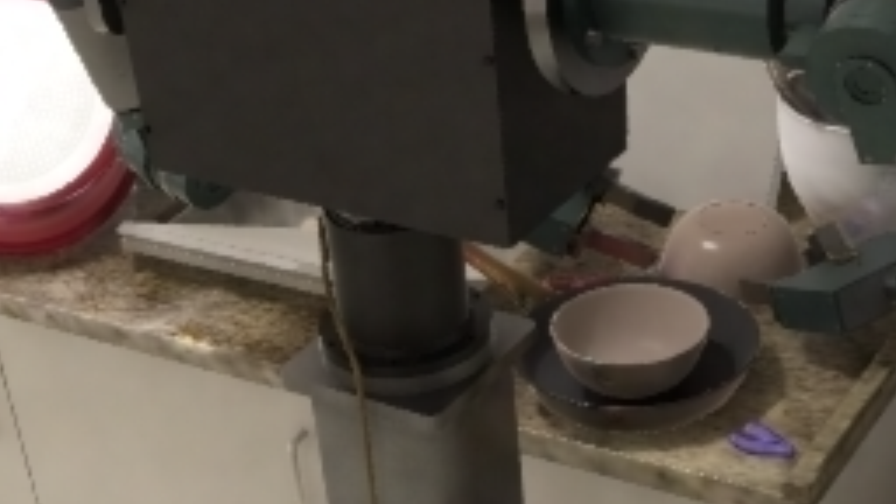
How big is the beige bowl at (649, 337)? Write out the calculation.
Physical span ≈ 15.2 cm
Edges: (553, 341), (707, 341)
Span in pixels = 707 − 553 = 154 px
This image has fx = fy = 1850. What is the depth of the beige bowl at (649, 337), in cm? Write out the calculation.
Depth = focal length × physical span ÷ span in pixels = 1850 × 15.2 ÷ 154 = 182.6 cm
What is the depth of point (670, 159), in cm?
202.8
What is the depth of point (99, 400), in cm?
216.0
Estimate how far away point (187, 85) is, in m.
1.31
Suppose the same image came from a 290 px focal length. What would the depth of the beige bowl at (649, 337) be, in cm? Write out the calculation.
Depth = focal length × physical span ÷ span in pixels = 290 × 15.2 ÷ 154 = 28.6 cm
